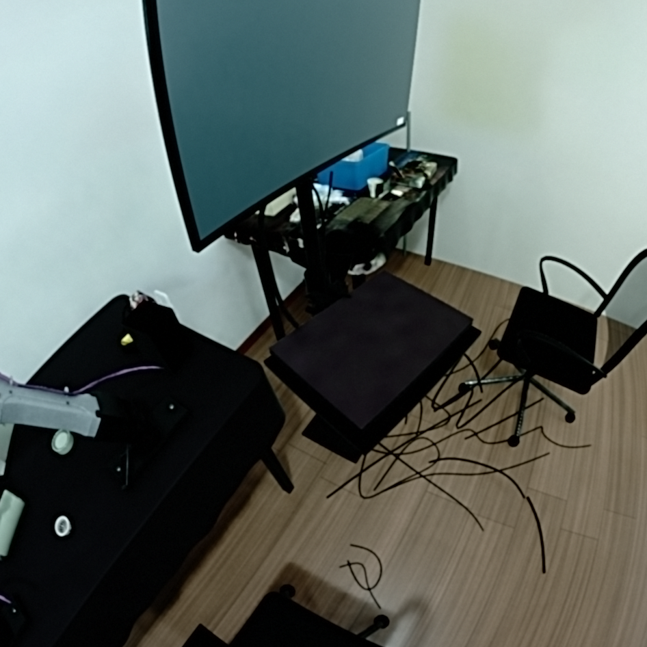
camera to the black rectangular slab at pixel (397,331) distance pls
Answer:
The black rectangular slab at pixel (397,331) sits about 59.6 cm away.
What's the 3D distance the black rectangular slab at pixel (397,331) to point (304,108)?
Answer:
It comes to 39.6 cm.
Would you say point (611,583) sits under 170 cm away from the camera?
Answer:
yep
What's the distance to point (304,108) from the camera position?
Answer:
That's 37.4 cm.
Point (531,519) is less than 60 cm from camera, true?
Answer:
nope
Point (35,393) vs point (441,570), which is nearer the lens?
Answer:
Point (35,393), by the look of it.
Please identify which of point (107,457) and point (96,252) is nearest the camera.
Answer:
Point (107,457) is closer.
